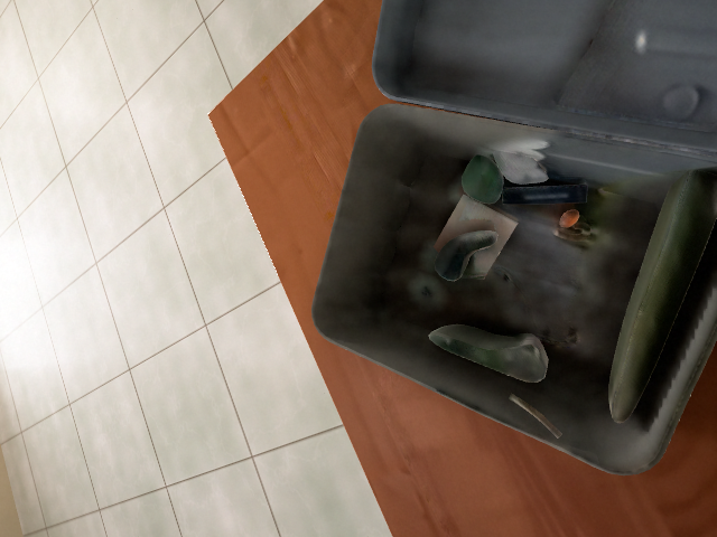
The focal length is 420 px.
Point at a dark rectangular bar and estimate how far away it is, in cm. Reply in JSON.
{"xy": [533, 197], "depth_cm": 23.3}
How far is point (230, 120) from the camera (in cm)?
35.6
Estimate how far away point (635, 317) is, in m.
0.183
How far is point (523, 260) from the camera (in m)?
0.247
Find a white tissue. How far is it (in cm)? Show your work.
Position in the image: (525, 171)
Opposite edges: (497, 165), (547, 175)
Apparent size = √((547 - 497)² + (175 - 165)²) = 51 px
Real size ≈ 2.7 cm
Distance = focal length · real size / apparent size = 420 · 2.7 / 51 = 22.2 cm
